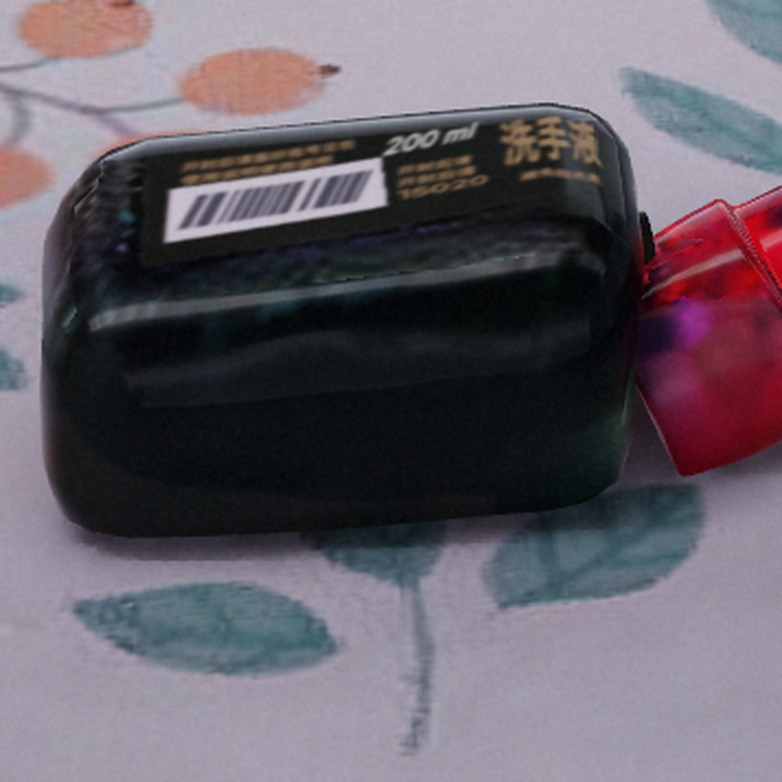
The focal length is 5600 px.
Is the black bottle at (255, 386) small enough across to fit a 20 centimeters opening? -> Yep
